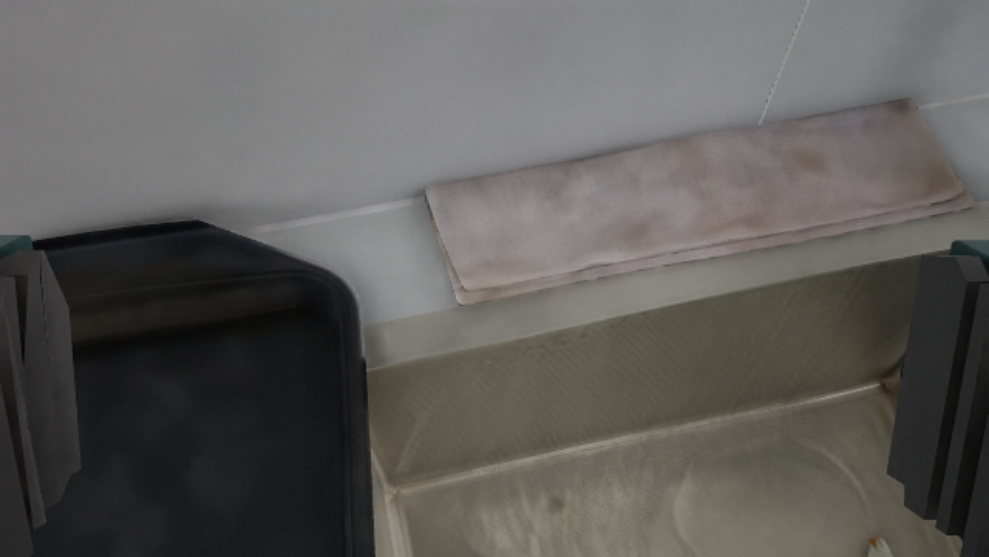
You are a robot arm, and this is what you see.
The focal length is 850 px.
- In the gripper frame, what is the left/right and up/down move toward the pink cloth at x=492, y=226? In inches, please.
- Left 0.1 inches, down 3.1 inches.
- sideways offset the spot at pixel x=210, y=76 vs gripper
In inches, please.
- Left 4.7 inches.
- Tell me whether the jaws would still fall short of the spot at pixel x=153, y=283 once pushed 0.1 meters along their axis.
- Yes.
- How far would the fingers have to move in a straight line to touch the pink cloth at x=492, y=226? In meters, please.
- 0.358 meters.
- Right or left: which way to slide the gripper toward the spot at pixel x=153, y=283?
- Left.
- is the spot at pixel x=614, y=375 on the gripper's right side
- Yes.
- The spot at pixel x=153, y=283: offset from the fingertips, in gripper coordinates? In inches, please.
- Left 6.5 inches, down 3.7 inches, forward 12.1 inches.
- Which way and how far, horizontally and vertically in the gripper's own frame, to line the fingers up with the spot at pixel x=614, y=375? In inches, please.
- Right 2.6 inches, down 6.7 inches.
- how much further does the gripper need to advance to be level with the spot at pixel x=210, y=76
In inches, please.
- 11.2 inches.
